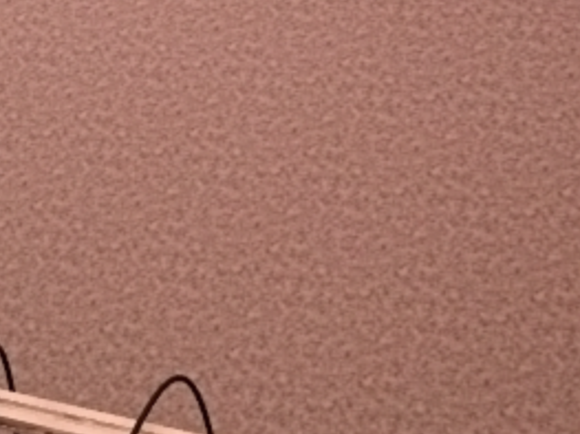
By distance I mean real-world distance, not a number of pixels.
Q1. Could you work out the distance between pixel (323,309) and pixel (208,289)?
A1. 0.5 feet

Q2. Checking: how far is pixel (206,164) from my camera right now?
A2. The camera is 6.5 feet from pixel (206,164).

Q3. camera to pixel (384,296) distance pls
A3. 6.0 feet or so.

